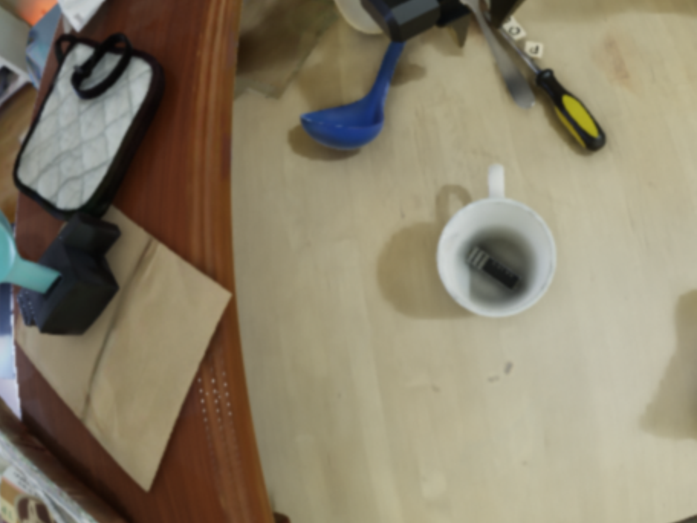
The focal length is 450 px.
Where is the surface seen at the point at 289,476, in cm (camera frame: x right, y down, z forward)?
(-6.7, 21.7, 42.1)

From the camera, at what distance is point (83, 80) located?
1.122 ft

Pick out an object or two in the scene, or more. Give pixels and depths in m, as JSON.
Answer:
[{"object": "grey pot holder", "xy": [98, 142], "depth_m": 0.326}, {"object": "brown paper", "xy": [144, 383], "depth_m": 0.295}, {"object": "foil tray", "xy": [40, 467], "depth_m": 0.281}, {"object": "white mug", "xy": [521, 227], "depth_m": 0.332}, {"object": "metal utensil", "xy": [509, 75], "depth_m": 0.397}]

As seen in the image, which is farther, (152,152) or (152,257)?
(152,152)

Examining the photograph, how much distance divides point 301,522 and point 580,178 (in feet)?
1.444

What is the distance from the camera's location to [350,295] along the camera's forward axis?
0.424 m

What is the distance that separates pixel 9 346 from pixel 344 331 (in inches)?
62.58

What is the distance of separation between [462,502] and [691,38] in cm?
54.3

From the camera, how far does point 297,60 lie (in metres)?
0.481

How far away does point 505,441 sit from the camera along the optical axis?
36.1cm

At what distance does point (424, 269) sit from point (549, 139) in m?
0.173

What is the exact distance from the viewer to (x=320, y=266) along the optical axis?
438mm

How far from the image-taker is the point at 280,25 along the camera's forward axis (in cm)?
50.0

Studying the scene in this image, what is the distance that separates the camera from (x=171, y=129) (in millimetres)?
323

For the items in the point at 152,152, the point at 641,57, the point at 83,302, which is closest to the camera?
the point at 83,302

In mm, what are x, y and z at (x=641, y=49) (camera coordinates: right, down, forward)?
(302, -223, 359)

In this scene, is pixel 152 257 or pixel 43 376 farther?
pixel 43 376

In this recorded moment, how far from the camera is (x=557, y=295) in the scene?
363mm
